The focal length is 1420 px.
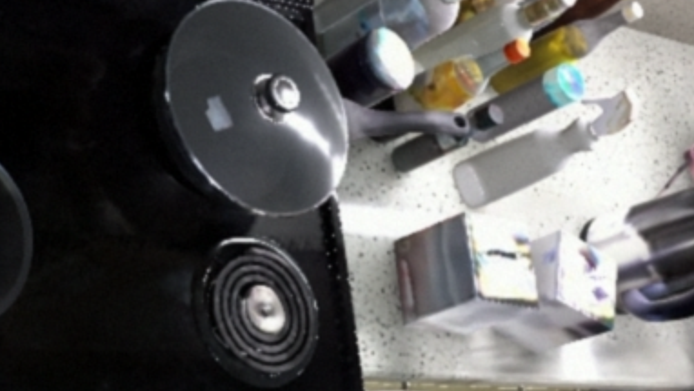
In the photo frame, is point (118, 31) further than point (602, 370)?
No

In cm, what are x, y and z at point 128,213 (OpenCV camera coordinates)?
(-24.0, 2.0, 155.5)

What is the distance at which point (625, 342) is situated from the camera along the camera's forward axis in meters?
2.177

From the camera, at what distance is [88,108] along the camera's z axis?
1563 millimetres

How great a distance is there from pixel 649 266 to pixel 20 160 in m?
0.994

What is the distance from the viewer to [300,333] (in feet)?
5.424

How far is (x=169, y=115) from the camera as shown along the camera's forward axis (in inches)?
60.52

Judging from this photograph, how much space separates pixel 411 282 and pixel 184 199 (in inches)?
15.06

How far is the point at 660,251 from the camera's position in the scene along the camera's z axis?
6.796ft

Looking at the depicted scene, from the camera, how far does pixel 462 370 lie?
6.282 ft

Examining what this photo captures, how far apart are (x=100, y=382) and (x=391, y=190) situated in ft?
1.977

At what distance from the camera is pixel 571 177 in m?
2.217

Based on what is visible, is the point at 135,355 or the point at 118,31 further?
the point at 118,31

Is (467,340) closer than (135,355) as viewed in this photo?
No

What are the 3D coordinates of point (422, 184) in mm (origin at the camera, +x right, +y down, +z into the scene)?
(103, -15, 1980)

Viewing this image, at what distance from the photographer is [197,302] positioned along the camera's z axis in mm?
1577

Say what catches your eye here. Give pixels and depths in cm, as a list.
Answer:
- steel kettle (671, 239): 205.9 cm
- frying pan (373, 119): 175.6 cm
- grey box (485, 253): 181.8 cm

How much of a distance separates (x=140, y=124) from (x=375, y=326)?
0.431 meters
